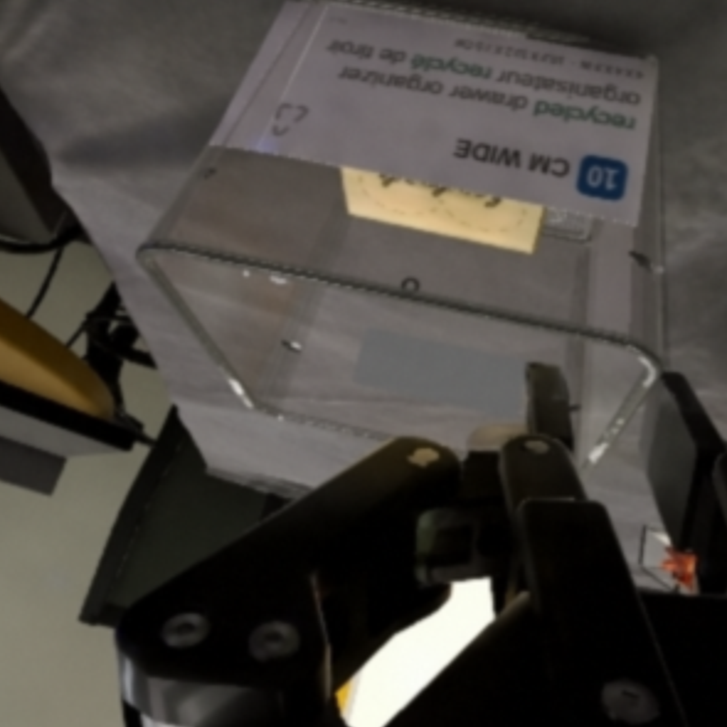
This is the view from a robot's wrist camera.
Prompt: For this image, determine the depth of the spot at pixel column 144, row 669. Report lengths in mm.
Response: Looking through the camera, the spot at pixel column 144, row 669 is about 82 millimeters away.

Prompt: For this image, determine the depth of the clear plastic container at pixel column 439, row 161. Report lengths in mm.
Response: Looking through the camera, the clear plastic container at pixel column 439, row 161 is about 144 millimeters away.

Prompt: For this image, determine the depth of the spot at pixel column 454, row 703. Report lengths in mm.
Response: Looking through the camera, the spot at pixel column 454, row 703 is about 78 millimeters away.

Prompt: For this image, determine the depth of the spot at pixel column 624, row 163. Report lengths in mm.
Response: Looking through the camera, the spot at pixel column 624, row 163 is about 141 millimeters away.

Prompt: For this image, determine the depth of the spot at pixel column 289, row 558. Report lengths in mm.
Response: Looking through the camera, the spot at pixel column 289, row 558 is about 97 millimeters away.

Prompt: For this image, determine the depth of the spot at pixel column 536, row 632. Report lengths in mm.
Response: Looking through the camera, the spot at pixel column 536, row 632 is about 86 millimeters away.

